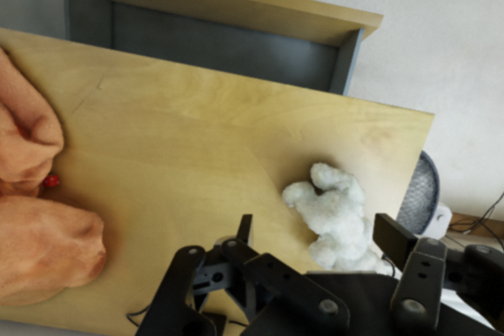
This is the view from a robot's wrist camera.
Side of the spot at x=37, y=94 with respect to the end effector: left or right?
Left.
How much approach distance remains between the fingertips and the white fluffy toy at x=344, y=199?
9.0 cm.
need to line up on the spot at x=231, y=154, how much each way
8.7 cm left; 2.5 cm up.
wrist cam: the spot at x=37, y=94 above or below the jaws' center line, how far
10.7 cm up.
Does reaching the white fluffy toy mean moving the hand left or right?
Right.
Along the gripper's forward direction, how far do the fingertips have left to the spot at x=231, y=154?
16.3 cm.
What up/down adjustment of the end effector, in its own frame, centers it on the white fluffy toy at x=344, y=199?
1.8 cm down.
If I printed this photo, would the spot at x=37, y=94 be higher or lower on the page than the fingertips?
Higher.
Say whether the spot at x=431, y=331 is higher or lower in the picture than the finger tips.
Lower.
